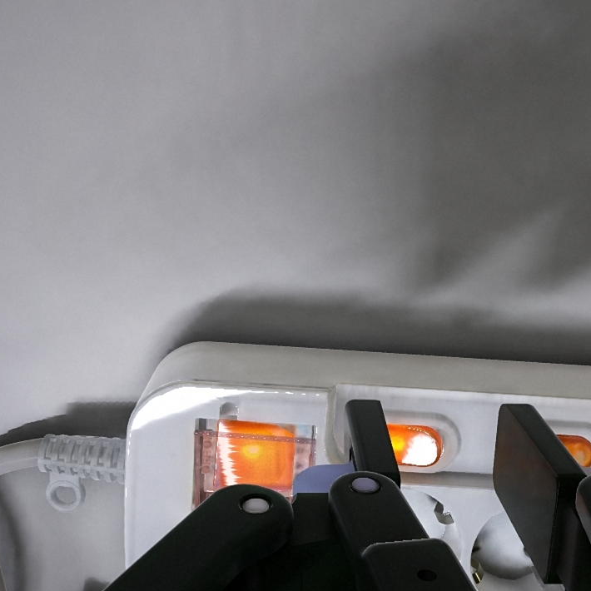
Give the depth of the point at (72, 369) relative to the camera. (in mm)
231
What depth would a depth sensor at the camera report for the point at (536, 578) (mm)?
226
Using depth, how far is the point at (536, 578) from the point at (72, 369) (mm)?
158
